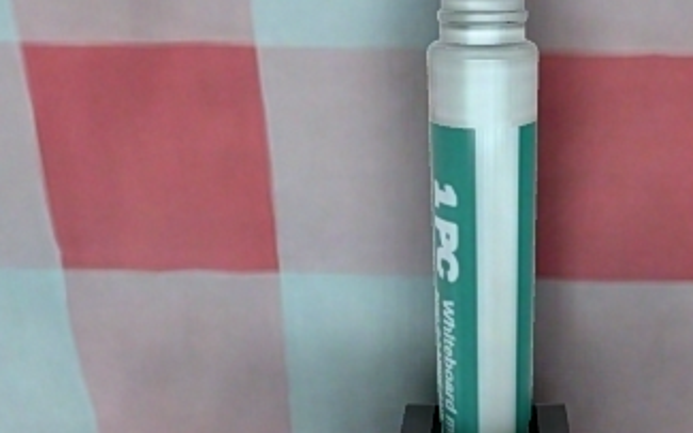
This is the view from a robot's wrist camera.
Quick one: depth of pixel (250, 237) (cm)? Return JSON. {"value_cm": 12.3}
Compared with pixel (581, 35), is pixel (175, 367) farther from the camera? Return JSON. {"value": true}
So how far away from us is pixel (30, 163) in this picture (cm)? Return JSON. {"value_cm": 12.9}
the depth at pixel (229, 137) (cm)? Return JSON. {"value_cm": 11.7}
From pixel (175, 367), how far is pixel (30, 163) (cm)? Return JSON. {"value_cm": 4.5}
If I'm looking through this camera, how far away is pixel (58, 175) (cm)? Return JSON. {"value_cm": 12.8}
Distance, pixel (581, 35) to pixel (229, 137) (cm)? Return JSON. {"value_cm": 6.2}
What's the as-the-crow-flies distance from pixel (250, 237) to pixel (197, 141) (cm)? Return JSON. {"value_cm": 1.9}
